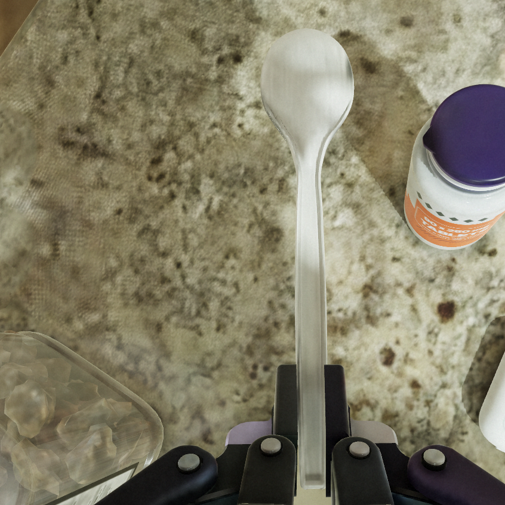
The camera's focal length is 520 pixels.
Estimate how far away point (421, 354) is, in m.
0.287
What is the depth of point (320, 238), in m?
0.184
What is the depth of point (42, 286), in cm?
32.5
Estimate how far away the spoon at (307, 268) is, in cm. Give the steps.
Actual size: about 16.3 cm
Edges: (307, 28), (307, 489)
Apparent size = 489 - 28 = 461 px
Distance = focal length * actual size / apparent size = 520 * 16.3 / 461 = 18.4 cm
